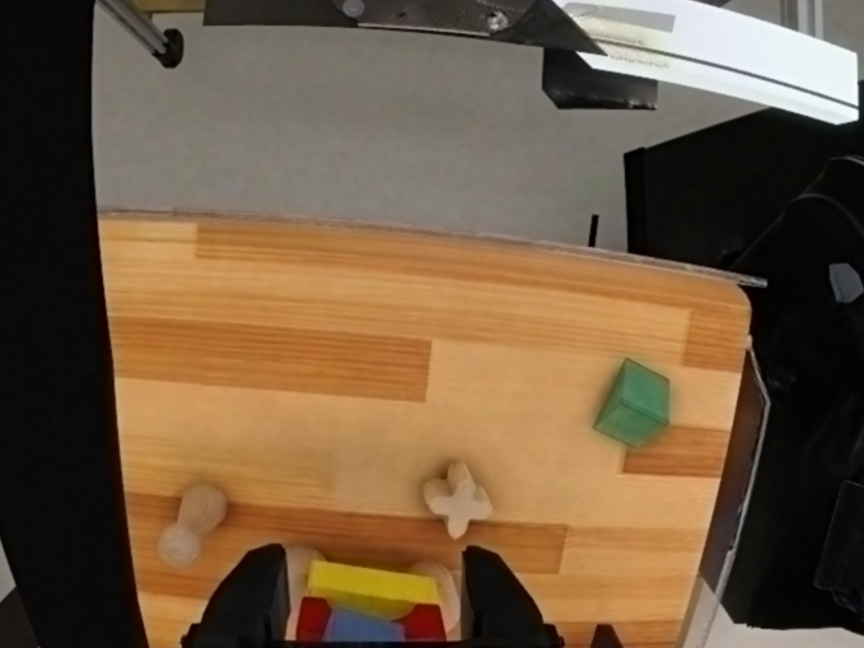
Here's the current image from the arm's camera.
1. Work out how far left or right the green triangular block at pixel column 622, row 411 is from the claw.
right 12.0cm
2. In the camera's picture, would you move the gripper up or down to point at the green triangular block at pixel column 622, row 411?
up
3. Estimate how far the wooden cross block at pixel column 442, row 497 sits to the left or right of the gripper tips.
right 3.0cm
4. Please tell me the depth of the green triangular block at pixel column 622, row 411 as seen from the camera.
30.9cm
5. The gripper tips — how far from pixel column 187, row 349?
16.7cm
6. gripper pushed 15cm where it points... still short of the wooden cross block at pixel column 442, row 497?
no
7. Would the hand remain short of pixel column 186, row 451 following a 6cm forward move along its axis?
yes
